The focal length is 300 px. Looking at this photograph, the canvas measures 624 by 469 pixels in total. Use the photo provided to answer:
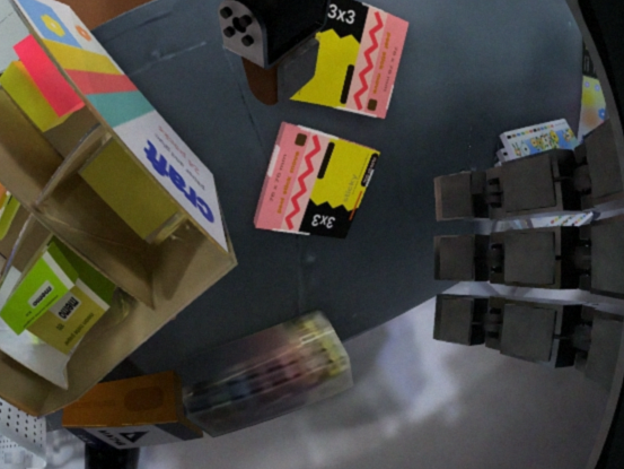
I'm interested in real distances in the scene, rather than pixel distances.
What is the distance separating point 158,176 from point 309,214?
0.429 feet

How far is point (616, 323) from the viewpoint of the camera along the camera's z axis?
6.4 centimetres

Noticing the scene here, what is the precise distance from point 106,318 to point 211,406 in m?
0.124

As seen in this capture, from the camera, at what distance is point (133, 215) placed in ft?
0.554

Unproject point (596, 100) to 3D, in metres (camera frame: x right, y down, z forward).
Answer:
(0.413, -0.202, 0.266)

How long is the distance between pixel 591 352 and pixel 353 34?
8.59 inches

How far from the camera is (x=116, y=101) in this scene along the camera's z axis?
11.0 cm

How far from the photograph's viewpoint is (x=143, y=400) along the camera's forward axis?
24.3cm

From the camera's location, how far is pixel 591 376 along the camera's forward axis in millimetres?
72

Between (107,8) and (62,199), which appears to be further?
(107,8)

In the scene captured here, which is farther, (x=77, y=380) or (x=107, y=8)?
(x=107, y=8)

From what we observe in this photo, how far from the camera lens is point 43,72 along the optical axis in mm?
100

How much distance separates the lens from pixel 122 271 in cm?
14.4

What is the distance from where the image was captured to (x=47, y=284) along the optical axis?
121 millimetres

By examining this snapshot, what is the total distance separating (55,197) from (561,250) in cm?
26.0

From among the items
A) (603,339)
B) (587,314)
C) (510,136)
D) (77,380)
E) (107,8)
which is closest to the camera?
(603,339)

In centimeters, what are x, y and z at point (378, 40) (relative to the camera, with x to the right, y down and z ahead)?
(4.5, -13.4, 17.4)
